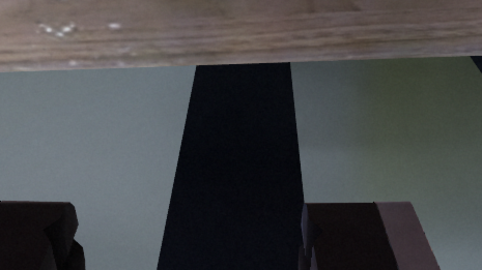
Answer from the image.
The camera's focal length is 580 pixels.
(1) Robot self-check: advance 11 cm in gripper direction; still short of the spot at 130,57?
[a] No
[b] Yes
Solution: [b]
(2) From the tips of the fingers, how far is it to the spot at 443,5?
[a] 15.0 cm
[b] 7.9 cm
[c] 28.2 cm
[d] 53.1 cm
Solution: [c]
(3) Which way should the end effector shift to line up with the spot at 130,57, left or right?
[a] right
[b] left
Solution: [b]
